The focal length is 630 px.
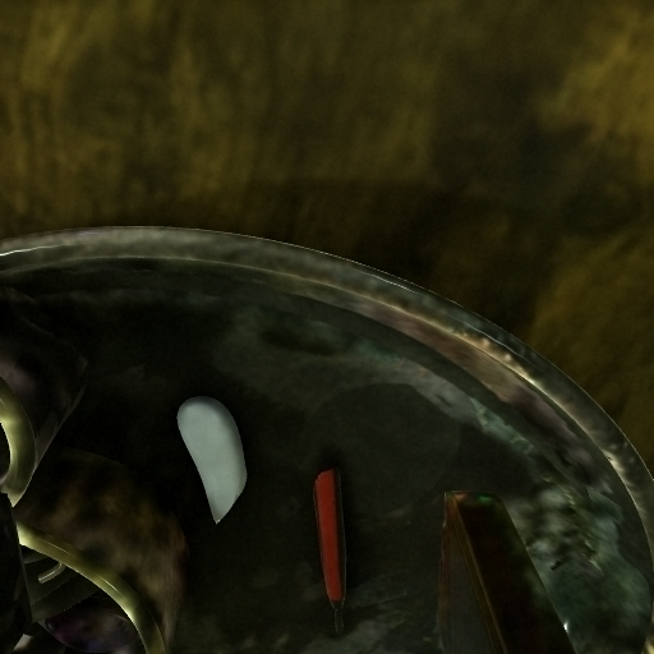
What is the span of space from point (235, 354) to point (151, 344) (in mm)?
24

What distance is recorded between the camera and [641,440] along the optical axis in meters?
0.21

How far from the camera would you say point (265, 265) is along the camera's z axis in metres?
0.13

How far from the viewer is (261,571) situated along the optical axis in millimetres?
236

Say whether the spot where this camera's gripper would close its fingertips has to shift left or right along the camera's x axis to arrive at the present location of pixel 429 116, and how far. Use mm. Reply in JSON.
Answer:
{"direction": "right", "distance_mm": 40}

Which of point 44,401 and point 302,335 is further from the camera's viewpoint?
point 302,335

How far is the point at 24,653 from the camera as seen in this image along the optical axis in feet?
0.79

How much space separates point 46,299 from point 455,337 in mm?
103

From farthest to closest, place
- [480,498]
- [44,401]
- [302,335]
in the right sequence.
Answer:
[302,335], [44,401], [480,498]

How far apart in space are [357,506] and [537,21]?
0.15 metres

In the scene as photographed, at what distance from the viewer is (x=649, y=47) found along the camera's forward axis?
152 millimetres

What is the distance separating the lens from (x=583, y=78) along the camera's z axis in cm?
15.5

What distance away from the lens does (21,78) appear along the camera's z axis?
153 millimetres

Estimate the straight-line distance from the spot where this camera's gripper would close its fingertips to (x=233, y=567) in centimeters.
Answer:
15.7

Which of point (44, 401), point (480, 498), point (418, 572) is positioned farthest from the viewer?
point (418, 572)

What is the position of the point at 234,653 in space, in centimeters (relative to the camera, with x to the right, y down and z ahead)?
(-3.8, 13.3, 25.6)

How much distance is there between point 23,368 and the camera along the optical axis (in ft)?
0.48

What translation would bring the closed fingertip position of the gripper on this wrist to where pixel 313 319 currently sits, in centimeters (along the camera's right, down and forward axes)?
(1.0, -3.2, 7.5)

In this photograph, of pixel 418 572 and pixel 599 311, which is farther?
pixel 418 572

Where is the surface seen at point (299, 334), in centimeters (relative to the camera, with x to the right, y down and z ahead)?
(-0.7, 0.2, 17.1)

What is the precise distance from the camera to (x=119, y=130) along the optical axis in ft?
0.52

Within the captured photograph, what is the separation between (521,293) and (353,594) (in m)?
0.13

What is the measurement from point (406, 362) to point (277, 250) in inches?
2.37

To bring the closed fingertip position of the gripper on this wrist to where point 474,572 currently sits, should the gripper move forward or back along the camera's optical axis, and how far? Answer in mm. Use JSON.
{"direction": "back", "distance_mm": 24}

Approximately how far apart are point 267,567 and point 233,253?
0.15 m

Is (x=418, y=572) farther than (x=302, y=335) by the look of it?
Yes

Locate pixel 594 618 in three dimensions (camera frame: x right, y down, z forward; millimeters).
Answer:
(88, 96, 208)
